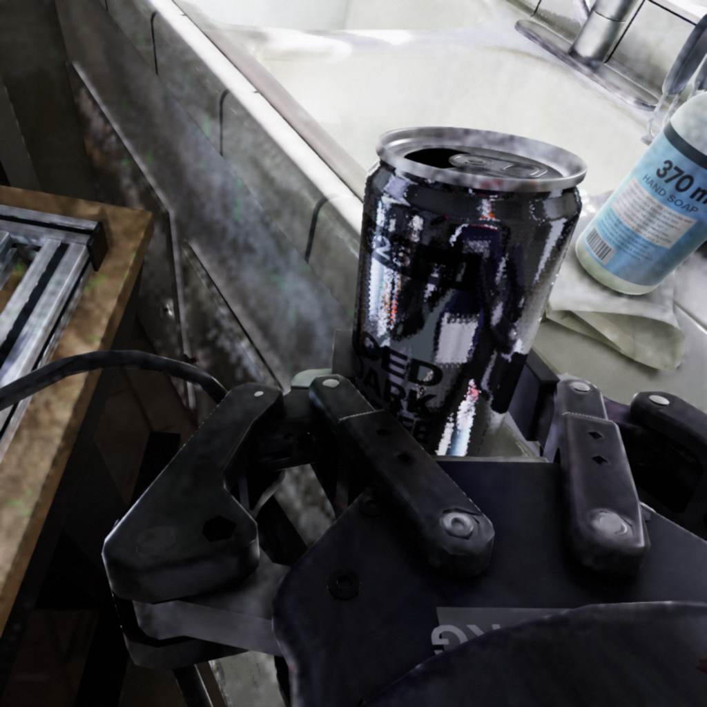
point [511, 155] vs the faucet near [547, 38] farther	The faucet near [547, 38].
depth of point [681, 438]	112 mm.
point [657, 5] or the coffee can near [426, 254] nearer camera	The coffee can near [426, 254].
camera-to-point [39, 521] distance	361 mm.
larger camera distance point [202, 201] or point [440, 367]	Point [202, 201].
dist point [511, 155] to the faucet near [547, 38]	699 mm.
